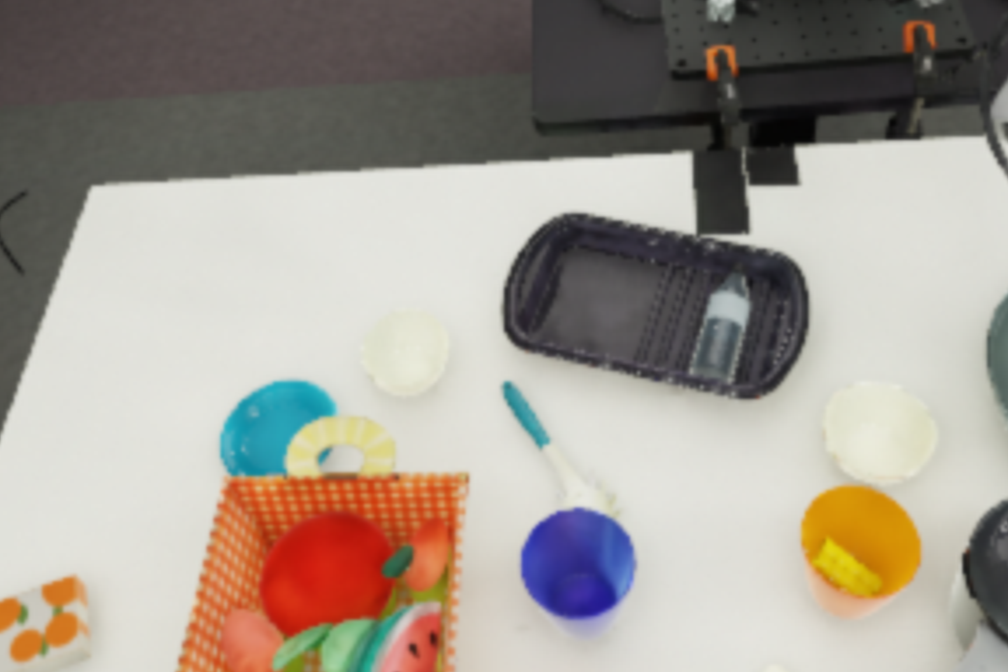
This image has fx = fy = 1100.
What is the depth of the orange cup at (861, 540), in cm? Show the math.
Physical size ~ 8.6 cm
Opposite edges: (861, 487), (861, 619)
Apparent size = 619 - 487 = 132 px
Distance = focal length * physical size / apparent size = 1100 * 8.6 / 132 = 71.7 cm
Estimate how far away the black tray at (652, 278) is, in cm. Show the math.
Physical size ~ 25.8 cm
Opposite edges: (507, 275), (808, 335)
Apparent size = sqrt((808 - 507)**2 + (335 - 275)**2) = 307 px
Distance = focal length * physical size / apparent size = 1100 * 25.8 / 307 = 92.4 cm
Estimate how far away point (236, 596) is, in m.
0.767
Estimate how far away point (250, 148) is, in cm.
227.1
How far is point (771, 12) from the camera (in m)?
1.159
